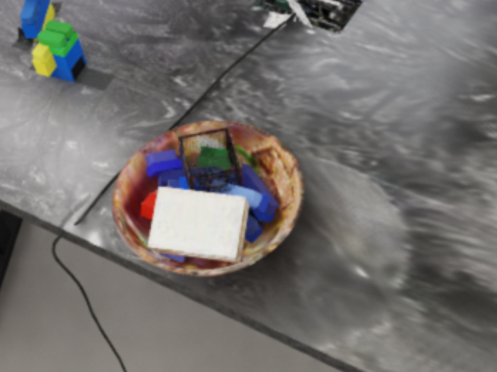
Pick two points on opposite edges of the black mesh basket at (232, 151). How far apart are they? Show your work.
Real size: about 10.9 cm
Opposite edges: (182, 167), (238, 157)
Size in the image = sqrt((238 - 182)^2 + (167 - 157)^2) = 57 px
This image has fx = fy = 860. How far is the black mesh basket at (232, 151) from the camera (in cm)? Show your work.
Depth = focal length * real size / size in the image = 860 * 10.9 / 57 = 164.5 cm
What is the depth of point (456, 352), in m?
1.445
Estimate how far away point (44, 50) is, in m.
1.836
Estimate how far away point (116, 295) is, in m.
2.726
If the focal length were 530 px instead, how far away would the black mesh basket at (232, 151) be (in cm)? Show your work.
Depth = focal length * real size / size in the image = 530 * 10.9 / 57 = 101.4 cm
